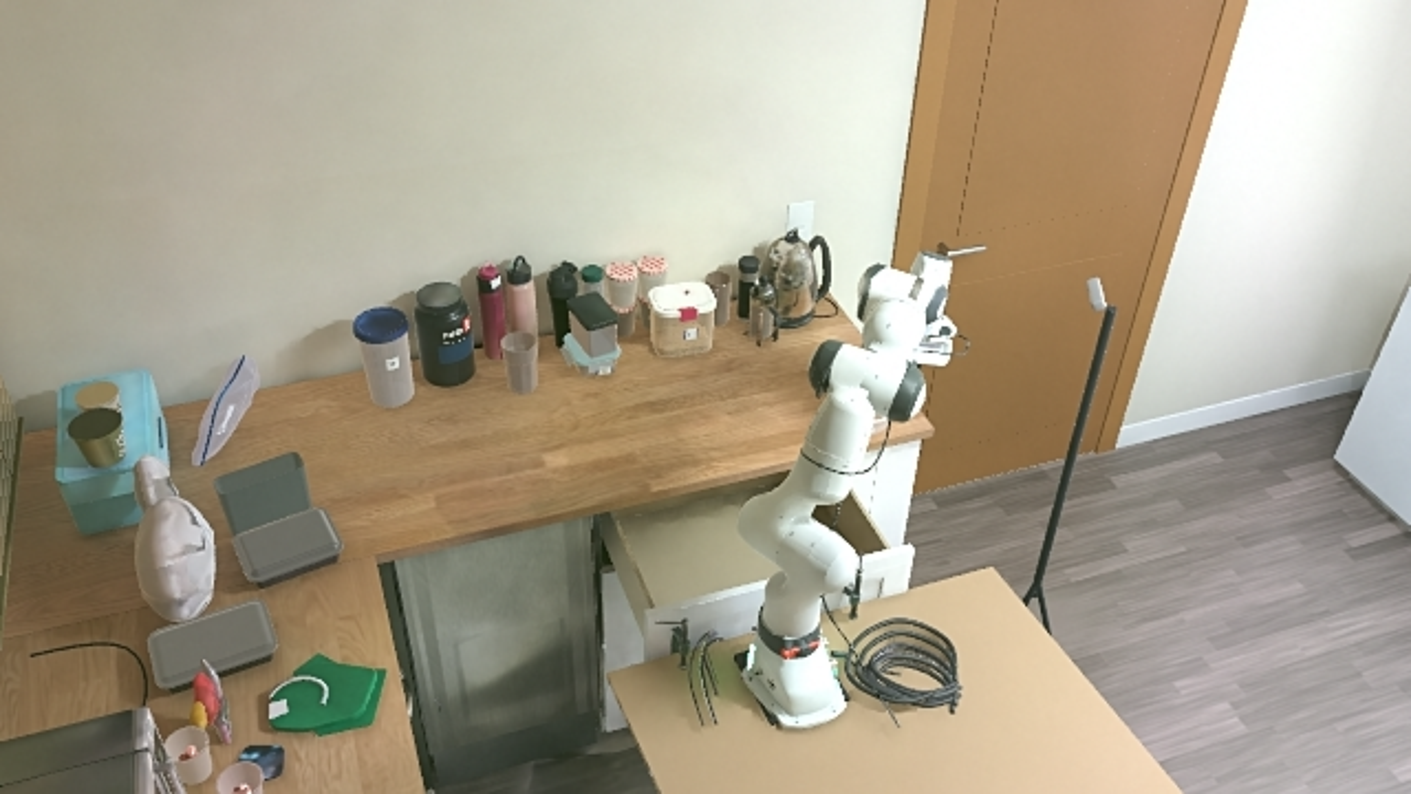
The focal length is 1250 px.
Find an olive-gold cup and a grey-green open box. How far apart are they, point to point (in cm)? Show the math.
Olive-gold cup: pixel (100, 433), depth ≈ 246.3 cm
Grey-green open box: pixel (237, 492), depth ≈ 248.8 cm
Difference in the image plane ≈ 28.7 cm
Depth difference = 248.8 − 246.3 = 2.5 cm
Straight-line distance = √(difference in the image plane² + depth difference²) = √(28.7² + 2.5²) = 28.8 cm
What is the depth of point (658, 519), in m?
2.943
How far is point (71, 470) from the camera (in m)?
2.504
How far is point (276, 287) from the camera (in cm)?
282.0
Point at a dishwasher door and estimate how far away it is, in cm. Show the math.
Position in the image: (512, 634)
Edges: (412, 657), (594, 615)
Apparent span = √((594 − 412)² + (657 − 615)²) = 187 px
Physical span ≈ 42.0 cm
Distance = focal length × physical span ÷ apparent span = 1250 × 42.0 ÷ 187 = 280.7 cm
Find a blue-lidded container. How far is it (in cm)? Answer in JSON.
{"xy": [389, 382], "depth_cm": 286.6}
